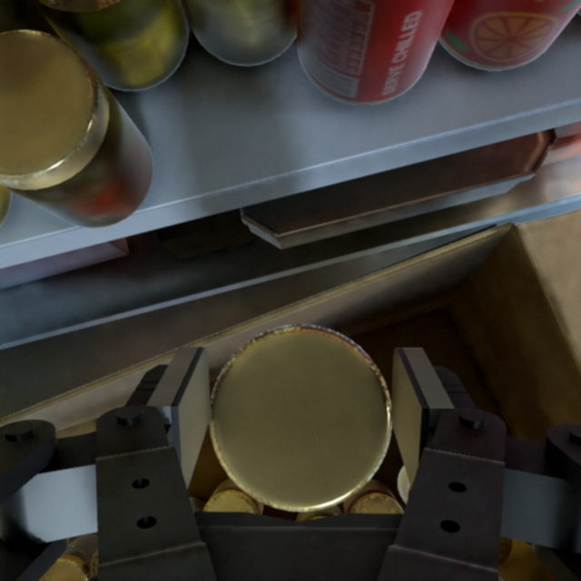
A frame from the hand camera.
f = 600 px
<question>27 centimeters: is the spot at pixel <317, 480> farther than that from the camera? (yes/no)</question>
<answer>no</answer>
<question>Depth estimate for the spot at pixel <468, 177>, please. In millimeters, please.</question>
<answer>404 millimeters</answer>
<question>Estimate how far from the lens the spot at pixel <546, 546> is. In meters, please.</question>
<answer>0.107 meters</answer>
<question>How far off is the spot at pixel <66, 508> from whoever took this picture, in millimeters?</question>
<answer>108 millimeters</answer>
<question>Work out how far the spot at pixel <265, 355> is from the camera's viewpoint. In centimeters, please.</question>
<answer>16.2 centimeters</answer>
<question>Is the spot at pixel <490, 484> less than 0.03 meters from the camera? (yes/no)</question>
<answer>no</answer>
